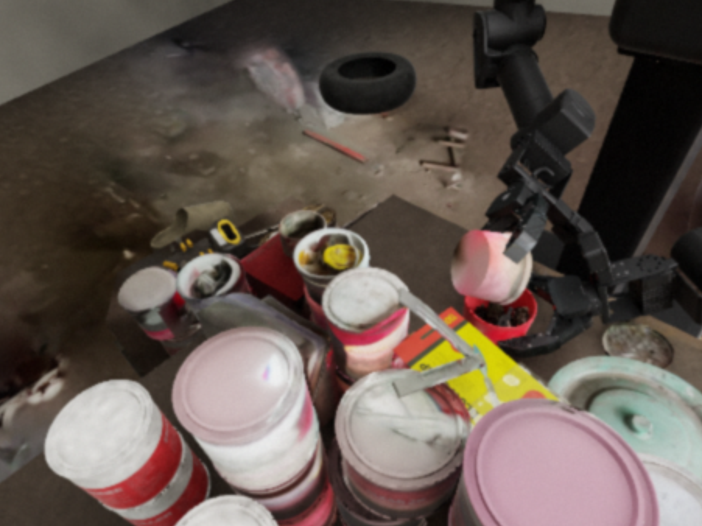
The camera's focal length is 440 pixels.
The vector from the paint can at (168, 509) to point (47, 364) has a length of 1402 mm.
Point (290, 420) lies at a distance from point (456, 424) of about 142 mm.
The estimated depth of point (47, 364) from the camera is 1590 mm.
Comparing point (645, 140) and the paint can at (168, 509), the more distant object is point (645, 140).
The scene depth at point (290, 420) is 352 mm.
